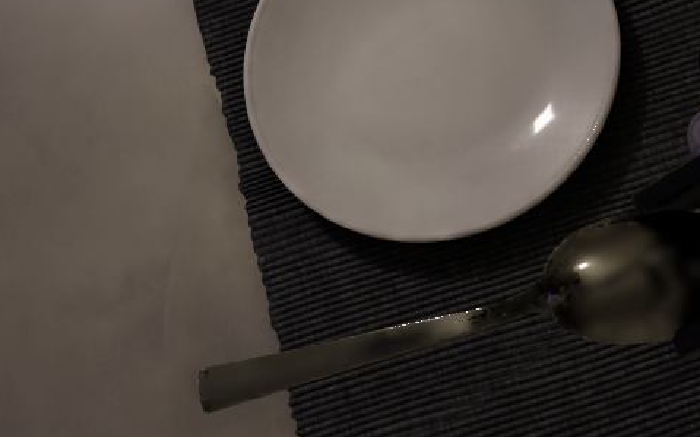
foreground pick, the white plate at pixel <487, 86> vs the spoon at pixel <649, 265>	the spoon
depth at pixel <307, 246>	45 cm
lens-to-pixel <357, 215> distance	44 cm
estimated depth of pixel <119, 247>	47 cm
